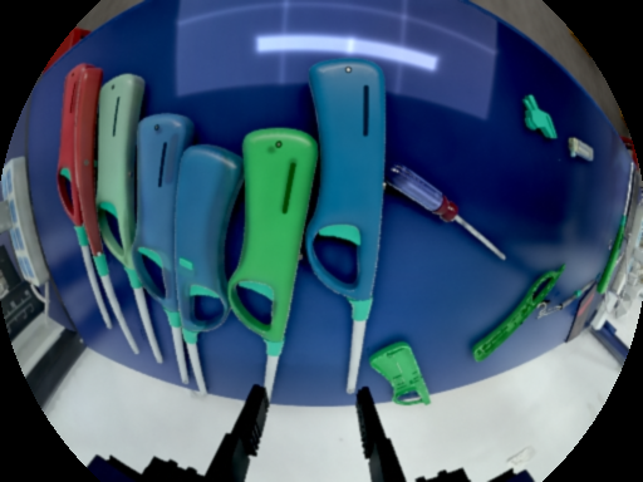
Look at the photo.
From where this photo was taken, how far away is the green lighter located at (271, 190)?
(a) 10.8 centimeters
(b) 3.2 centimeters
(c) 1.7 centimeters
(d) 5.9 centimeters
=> (a) 10.8 centimeters
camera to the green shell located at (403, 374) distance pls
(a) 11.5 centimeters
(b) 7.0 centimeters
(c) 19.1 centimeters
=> (c) 19.1 centimeters
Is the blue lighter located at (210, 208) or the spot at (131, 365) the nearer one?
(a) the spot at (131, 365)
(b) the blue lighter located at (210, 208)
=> (b) the blue lighter located at (210, 208)
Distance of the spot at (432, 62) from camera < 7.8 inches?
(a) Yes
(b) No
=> (a) Yes
